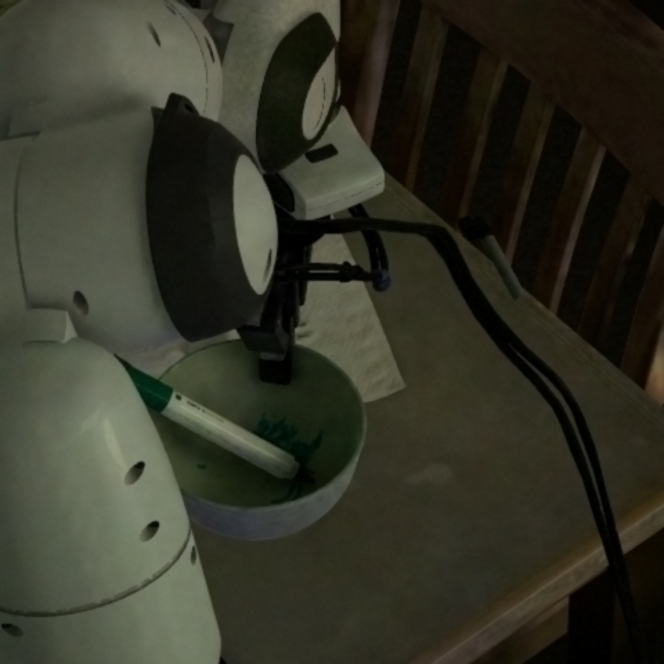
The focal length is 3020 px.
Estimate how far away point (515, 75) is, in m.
3.55
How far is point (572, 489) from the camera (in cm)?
217.9
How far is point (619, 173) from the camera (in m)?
3.43
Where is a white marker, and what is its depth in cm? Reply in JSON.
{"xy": [206, 429], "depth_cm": 202.8}
